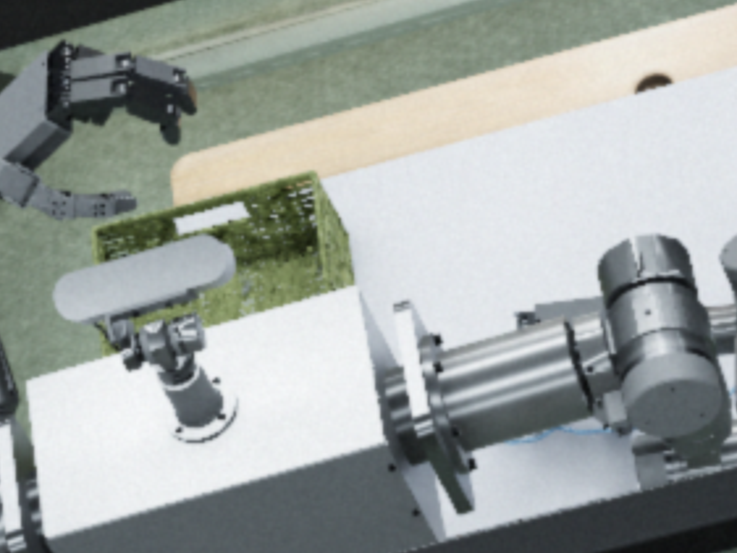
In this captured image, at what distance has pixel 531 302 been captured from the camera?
461.9 cm

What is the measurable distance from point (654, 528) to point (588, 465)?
1630mm

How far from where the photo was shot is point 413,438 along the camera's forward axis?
12.522 feet

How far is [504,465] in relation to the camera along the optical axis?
4515 mm

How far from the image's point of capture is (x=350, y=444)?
3742 mm

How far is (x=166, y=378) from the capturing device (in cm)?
373.4

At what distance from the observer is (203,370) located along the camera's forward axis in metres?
3.758

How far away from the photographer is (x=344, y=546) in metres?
3.851

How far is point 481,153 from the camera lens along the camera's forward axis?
4.747 meters

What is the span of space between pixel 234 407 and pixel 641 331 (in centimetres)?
36.2

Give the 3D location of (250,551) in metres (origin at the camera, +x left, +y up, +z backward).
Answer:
(0.105, -0.245, -3.836)

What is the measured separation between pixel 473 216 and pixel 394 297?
127 millimetres

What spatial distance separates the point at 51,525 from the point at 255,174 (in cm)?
112.6

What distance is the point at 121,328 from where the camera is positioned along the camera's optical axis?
3708 mm

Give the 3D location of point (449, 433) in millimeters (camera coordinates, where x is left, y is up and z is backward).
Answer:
(-71, -138, -3792)

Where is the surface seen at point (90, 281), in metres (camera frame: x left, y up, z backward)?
(0.239, -0.005, -3.711)
